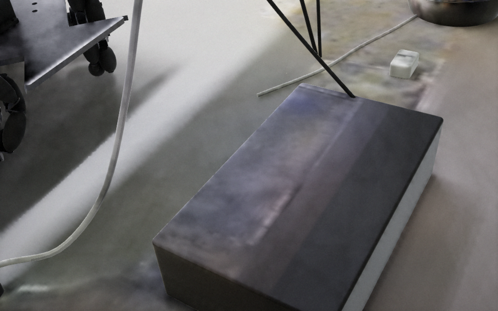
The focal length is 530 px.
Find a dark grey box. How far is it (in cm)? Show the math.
Pixel: (293, 174)
Endpoints: (223, 165), (392, 250)
Span in the image = sqrt((392 - 223)^2 + (250 - 165)^2) = 189 px
True span: about 20.7 cm
Depth = focal length * true span / span in the image = 530 * 20.7 / 189 = 58.0 cm
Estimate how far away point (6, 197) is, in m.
0.72
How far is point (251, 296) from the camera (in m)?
0.48
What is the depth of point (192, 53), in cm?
98.6
